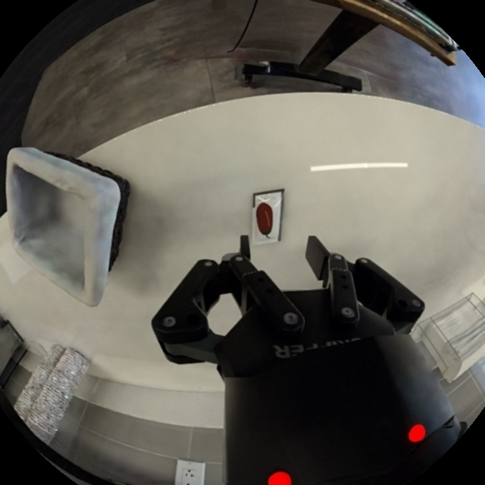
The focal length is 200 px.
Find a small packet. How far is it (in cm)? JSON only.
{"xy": [265, 202], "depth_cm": 21.9}
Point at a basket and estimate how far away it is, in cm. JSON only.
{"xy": [69, 232], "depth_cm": 21.8}
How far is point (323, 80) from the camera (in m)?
0.68
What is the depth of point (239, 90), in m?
0.83
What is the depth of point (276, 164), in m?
0.21
